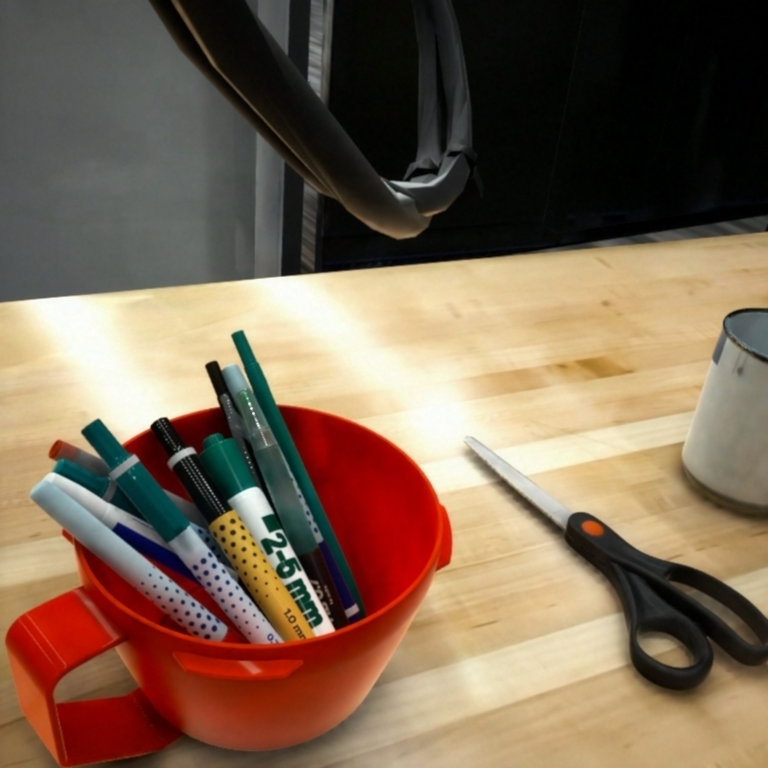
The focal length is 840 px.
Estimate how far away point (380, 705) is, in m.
0.345
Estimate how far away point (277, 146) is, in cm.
9.3
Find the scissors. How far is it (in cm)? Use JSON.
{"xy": [673, 612], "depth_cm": 39.1}
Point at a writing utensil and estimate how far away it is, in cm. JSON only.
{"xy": [294, 508], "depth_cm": 34.9}
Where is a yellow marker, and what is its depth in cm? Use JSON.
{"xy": [283, 623], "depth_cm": 31.9}
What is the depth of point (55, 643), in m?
0.267
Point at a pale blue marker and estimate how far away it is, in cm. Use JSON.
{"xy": [177, 601], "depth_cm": 30.1}
